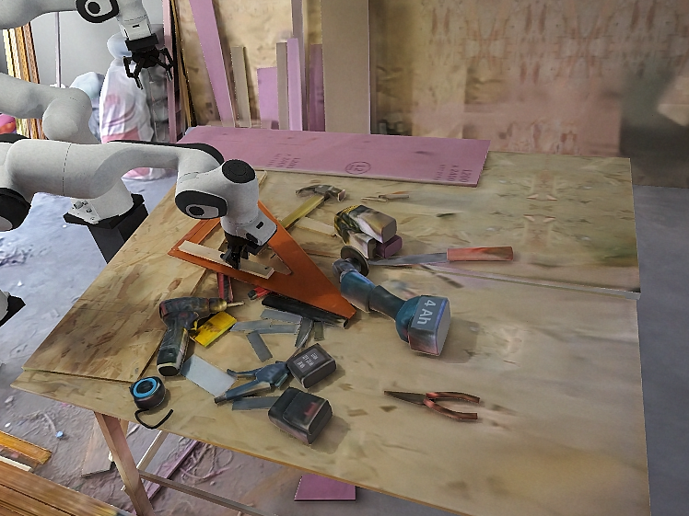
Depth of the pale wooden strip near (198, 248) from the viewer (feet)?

4.8 feet, roughly.

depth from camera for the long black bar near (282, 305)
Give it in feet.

About 4.3 feet.

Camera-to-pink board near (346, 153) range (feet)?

Its depth is about 6.1 feet.

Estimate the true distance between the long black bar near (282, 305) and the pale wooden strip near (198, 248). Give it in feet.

It comes to 1.1 feet.

